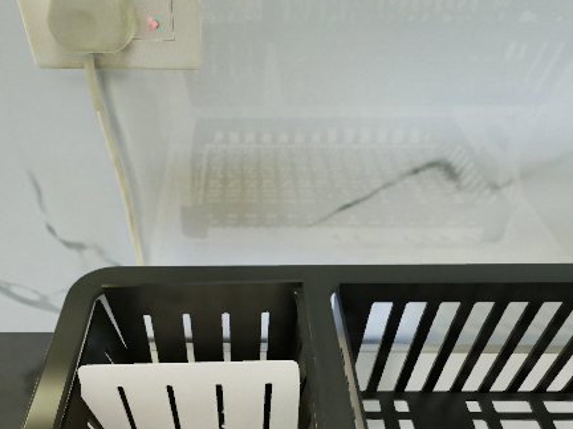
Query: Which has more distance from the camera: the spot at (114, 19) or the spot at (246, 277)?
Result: spot at (114, 19)
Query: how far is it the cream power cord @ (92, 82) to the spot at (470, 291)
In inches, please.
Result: 11
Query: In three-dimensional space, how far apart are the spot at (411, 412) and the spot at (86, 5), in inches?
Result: 12
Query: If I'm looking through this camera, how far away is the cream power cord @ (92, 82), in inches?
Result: 13
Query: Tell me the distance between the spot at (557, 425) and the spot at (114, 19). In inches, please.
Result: 21
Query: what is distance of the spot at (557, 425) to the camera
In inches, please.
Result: 19
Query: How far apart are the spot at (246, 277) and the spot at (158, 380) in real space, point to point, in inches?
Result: 3
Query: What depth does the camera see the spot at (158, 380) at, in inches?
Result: 7
